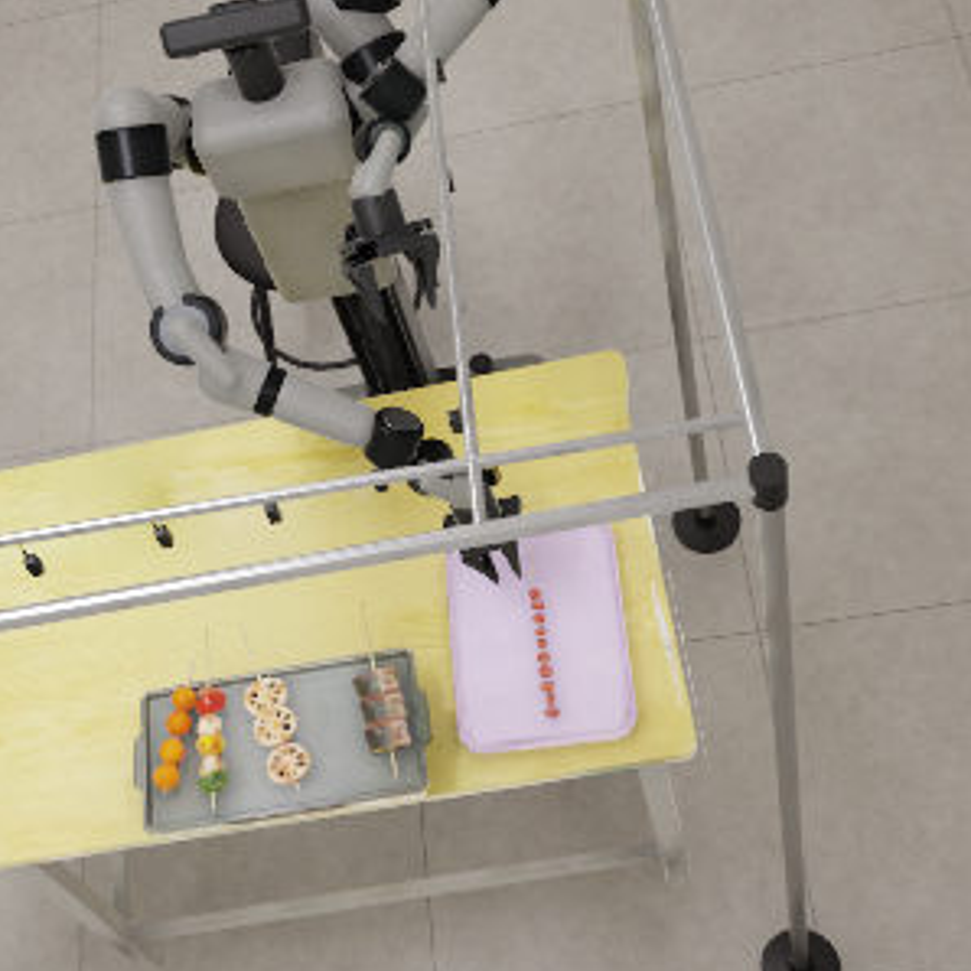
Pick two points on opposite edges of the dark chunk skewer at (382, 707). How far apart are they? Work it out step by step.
Real size ≈ 12.7 cm
Edge pixels: (371, 661), (394, 757)
Apparent size = √((394 - 371)² + (757 - 661)²) = 99 px
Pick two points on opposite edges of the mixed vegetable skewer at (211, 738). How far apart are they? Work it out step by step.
Real size ≈ 13.9 cm
Edge pixels: (211, 687), (211, 795)
Apparent size = 795 - 687 = 108 px
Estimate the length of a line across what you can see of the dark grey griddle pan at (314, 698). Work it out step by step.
Real size ≈ 38.6 cm
Edge pixels: (133, 763), (429, 717)
Apparent size = √((429 - 133)² + (763 - 717)²) = 300 px
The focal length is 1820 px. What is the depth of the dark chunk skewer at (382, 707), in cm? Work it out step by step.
Distance from the camera = focal length × real size / apparent size = 1820 × 12.7 / 99 = 233.5 cm
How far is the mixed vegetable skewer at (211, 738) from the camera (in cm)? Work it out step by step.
Distance from the camera = focal length × real size / apparent size = 1820 × 13.9 / 108 = 234.2 cm
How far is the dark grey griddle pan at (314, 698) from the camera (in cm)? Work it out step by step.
Distance from the camera = focal length × real size / apparent size = 1820 × 38.6 / 300 = 234.2 cm
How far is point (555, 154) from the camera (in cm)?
369.7
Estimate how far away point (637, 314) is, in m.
3.458
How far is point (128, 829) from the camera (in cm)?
236.3
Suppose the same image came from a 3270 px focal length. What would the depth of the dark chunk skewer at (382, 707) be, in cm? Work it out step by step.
Distance from the camera = focal length × real size / apparent size = 3270 × 12.7 / 99 = 419.5 cm
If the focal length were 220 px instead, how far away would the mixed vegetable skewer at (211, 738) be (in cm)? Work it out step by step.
Distance from the camera = focal length × real size / apparent size = 220 × 13.9 / 108 = 28.3 cm
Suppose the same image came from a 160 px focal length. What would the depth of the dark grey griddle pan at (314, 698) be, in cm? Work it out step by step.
Distance from the camera = focal length × real size / apparent size = 160 × 38.6 / 300 = 20.6 cm
